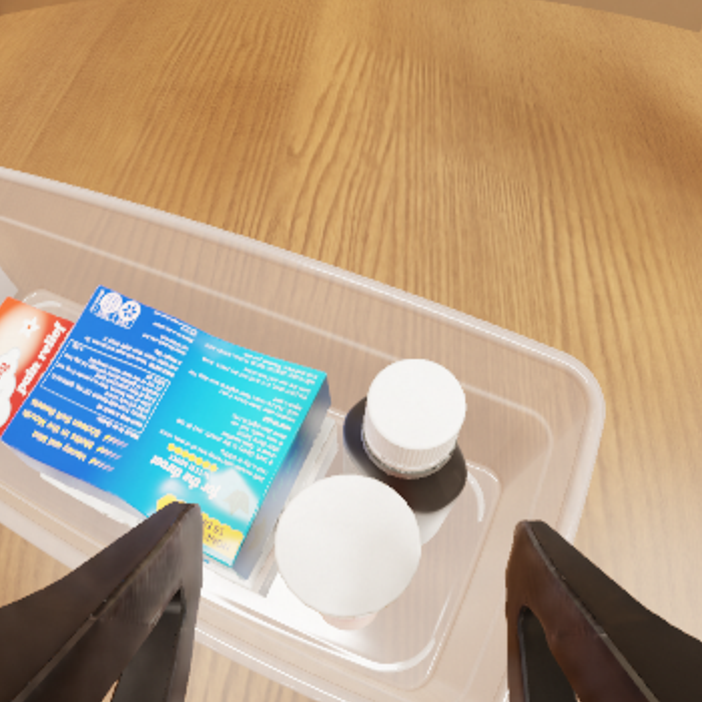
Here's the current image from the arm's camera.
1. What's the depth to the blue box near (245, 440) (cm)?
Approximately 21.2 cm.
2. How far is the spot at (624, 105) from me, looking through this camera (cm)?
Depth: 42.0 cm.
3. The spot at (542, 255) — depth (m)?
I'd say 0.343 m.
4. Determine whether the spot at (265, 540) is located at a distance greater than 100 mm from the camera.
yes
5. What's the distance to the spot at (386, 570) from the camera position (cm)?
It's about 12.5 cm away.
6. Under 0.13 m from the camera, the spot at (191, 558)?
yes
